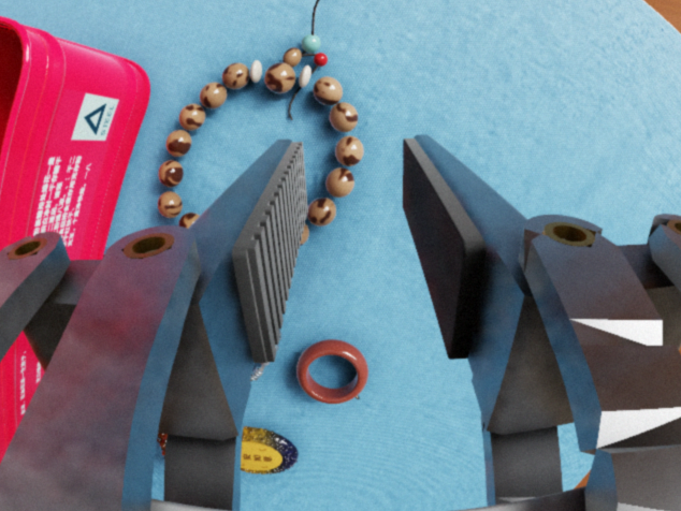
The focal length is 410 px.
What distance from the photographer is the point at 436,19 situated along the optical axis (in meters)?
0.131

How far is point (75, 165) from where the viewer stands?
0.378 ft

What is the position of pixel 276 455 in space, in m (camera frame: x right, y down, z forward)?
(-0.028, 0.090, 0.168)

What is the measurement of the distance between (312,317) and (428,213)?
0.094 metres

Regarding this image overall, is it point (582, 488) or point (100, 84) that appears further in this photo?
point (100, 84)

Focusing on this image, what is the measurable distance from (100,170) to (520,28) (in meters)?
0.168

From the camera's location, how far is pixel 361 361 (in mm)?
155

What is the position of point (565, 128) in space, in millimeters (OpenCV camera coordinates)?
(88, -49, 138)

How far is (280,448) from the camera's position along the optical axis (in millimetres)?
168

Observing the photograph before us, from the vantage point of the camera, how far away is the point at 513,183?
144 mm

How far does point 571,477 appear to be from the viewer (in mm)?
177

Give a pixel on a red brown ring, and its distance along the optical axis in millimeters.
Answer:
[332,398], 158 millimeters

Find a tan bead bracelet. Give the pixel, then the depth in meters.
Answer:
(280, 78), 0.129 meters

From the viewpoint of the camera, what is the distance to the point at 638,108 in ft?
0.437

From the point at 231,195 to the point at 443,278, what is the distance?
0.124 feet

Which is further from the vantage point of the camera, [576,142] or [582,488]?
[576,142]

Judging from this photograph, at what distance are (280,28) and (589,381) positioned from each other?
15.0cm

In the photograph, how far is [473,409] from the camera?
0.167 meters
